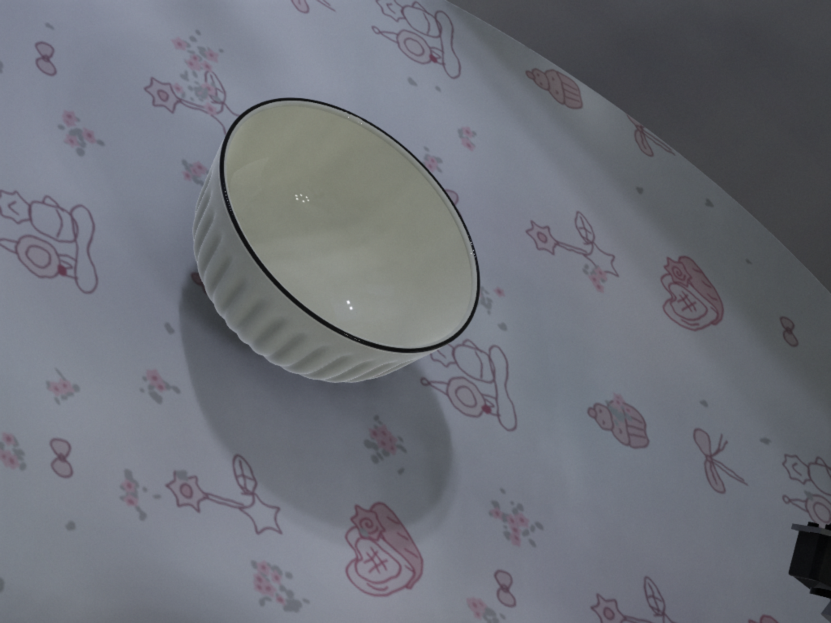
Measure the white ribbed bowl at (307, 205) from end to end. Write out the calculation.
True size ≈ 11.9 cm
Endpoints: (203, 183), (472, 317)
Size in pixels = √((472 - 203)² + (317 - 183)²) = 301 px
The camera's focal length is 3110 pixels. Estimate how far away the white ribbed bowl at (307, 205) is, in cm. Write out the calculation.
Depth = focal length × true size / size in pixels = 3110 × 11.9 / 301 = 123.0 cm
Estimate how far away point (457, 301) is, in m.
1.227
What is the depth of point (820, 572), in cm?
107.2
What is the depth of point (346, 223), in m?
1.263
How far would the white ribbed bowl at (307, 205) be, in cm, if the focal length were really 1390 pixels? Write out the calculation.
Depth = focal length × true size / size in pixels = 1390 × 11.9 / 301 = 55.0 cm
